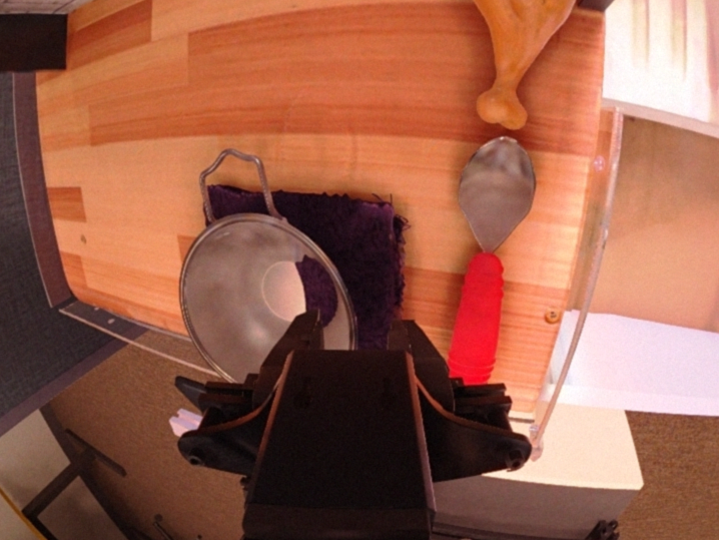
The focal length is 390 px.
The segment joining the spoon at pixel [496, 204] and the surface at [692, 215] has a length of one hundred eighty-five millimetres.
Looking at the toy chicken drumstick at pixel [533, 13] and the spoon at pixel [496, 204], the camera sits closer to the toy chicken drumstick.
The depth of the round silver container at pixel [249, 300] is two hundred seven millimetres.
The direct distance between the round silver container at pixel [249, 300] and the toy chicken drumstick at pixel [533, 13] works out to one hundred eighty-seven millimetres.
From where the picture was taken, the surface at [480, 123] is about one hundred forty-six millimetres away.
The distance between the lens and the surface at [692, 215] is two hundred four millimetres.
